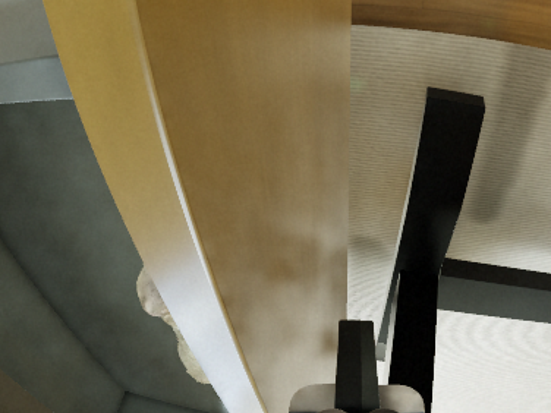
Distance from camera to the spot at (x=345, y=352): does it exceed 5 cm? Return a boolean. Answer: true
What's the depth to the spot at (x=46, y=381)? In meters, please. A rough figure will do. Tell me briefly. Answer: The z-distance from the camera to the spot at (x=46, y=381) is 0.57 m.
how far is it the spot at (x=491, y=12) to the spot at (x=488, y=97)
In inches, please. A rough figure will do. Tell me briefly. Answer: From the spot at (x=491, y=12) to the spot at (x=488, y=97) it is 5 in.
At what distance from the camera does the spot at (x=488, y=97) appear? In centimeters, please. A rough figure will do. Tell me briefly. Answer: The spot at (x=488, y=97) is at a depth of 52 cm.
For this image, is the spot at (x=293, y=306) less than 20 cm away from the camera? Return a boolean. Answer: true
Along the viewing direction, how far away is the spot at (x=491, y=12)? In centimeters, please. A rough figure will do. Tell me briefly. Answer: The spot at (x=491, y=12) has a depth from the camera of 45 cm.
